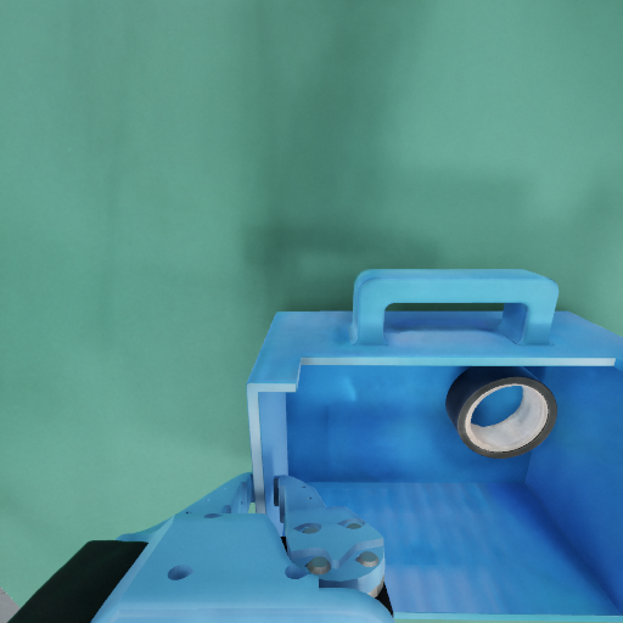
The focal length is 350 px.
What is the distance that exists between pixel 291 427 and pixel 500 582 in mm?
127

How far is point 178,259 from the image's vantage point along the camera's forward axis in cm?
20.0

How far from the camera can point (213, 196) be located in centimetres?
18.7

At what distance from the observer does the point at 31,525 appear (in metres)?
0.283

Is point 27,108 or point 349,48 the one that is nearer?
point 349,48

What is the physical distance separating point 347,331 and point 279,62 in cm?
13.2

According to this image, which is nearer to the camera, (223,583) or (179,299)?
(223,583)

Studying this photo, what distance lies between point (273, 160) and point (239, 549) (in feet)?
0.548

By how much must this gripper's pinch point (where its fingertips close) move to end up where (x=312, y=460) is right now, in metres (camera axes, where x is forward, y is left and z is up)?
(0.065, -0.009, -0.020)

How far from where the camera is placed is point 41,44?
0.562ft

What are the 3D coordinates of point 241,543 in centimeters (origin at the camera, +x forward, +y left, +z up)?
(7.1, 1.4, -4.8)

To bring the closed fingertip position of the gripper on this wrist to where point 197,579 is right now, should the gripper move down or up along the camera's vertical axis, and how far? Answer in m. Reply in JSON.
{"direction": "up", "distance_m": 0.027}

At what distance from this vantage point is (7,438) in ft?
0.837

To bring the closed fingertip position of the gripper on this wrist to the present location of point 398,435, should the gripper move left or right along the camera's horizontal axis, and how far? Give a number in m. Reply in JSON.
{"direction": "right", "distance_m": 0.062}

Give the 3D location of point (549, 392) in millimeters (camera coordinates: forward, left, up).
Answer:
(179, -123, -42)

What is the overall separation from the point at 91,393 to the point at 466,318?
0.242 metres

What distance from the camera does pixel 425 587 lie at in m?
0.164

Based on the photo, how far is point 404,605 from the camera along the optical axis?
0.157 meters

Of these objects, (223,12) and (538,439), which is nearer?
(223,12)

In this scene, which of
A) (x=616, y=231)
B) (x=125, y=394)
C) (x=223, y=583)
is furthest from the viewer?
(x=125, y=394)

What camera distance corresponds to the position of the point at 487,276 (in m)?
0.142

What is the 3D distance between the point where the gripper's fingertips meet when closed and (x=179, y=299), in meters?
0.120

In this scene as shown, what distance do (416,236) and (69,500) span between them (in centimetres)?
32.0

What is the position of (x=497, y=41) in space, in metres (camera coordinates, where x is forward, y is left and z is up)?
(0.155, -0.083, 0.121)

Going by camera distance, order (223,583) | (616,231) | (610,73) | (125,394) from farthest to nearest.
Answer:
1. (125,394)
2. (616,231)
3. (610,73)
4. (223,583)

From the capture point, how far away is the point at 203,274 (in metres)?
0.202

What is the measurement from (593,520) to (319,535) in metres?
0.173
